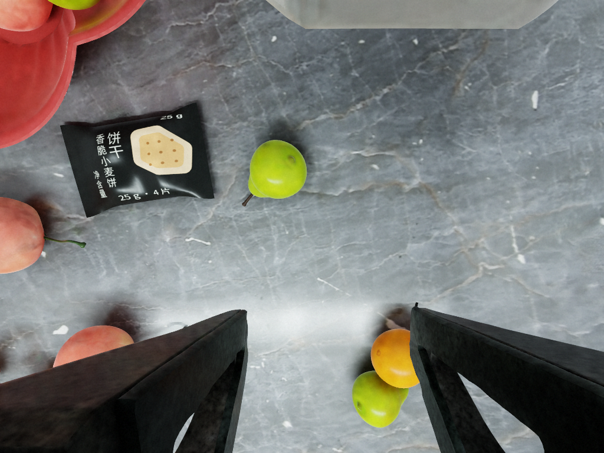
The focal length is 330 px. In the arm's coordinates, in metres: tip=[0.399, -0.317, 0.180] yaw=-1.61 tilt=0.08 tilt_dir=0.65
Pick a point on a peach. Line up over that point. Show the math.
Peach: at (16, 239)
Where the gripper would land: (323, 247)
Offset right in the picture ~ -0.166 m
Offset up in the picture ~ 0.012 m
Picture right, in the arm's axes = (cos(yaw), sin(yaw)) = (cos(-1.61), sin(-1.61)) = (-0.039, -0.999)
Picture up, in the arm's axes = (-sin(yaw), cos(yaw)) = (0.999, -0.039)
Move = offset right * picture right + offset up * picture up = -0.166 * (-0.039, -0.999) + 0.012 * (0.999, -0.039) = (0.018, 0.165) m
Goal = tip + move = (0.399, -0.317) + (0.018, 0.165) = (0.417, -0.152) m
Length of the move = sqrt(0.018**2 + 0.165**2) = 0.166 m
Lined up before the move (within 0.02 m)? 0.166 >= 0.02, so no
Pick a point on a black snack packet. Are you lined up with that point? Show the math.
Black snack packet: at (138, 177)
Where the gripper would land: (323, 247)
Offset right in the picture ~ -0.105 m
Offset up in the picture ~ 0.044 m
Picture right, in the arm's axes = (cos(yaw), sin(yaw)) = (cos(-1.61), sin(-1.61)) = (-0.039, -0.999)
Picture up, in the arm's axes = (-sin(yaw), cos(yaw)) = (0.999, -0.039)
Move = offset right * picture right + offset up * picture up = -0.105 * (-0.039, -0.999) + 0.044 * (0.999, -0.039) = (0.048, 0.103) m
Goal = tip + move = (0.399, -0.317) + (0.048, 0.103) = (0.447, -0.214) m
Length of the move = sqrt(0.048**2 + 0.103**2) = 0.114 m
Lined up (within 0.02 m)? 0.114 >= 0.02, so no
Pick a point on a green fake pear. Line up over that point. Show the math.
Green fake pear: at (279, 170)
Where the gripper would land: (323, 247)
Offset right in the picture ~ -0.023 m
Offset up in the picture ~ 0.048 m
Picture right, in the arm's axes = (cos(yaw), sin(yaw)) = (cos(-1.61), sin(-1.61)) = (-0.039, -0.999)
Picture up, in the arm's axes = (-sin(yaw), cos(yaw)) = (0.999, -0.039)
Move = offset right * picture right + offset up * picture up = -0.023 * (-0.039, -0.999) + 0.048 * (0.999, -0.039) = (0.049, 0.021) m
Goal = tip + move = (0.399, -0.317) + (0.049, 0.021) = (0.448, -0.296) m
Length of the move = sqrt(0.049**2 + 0.021**2) = 0.053 m
Lined up before the move (within 0.02 m)? 0.053 >= 0.02, so no
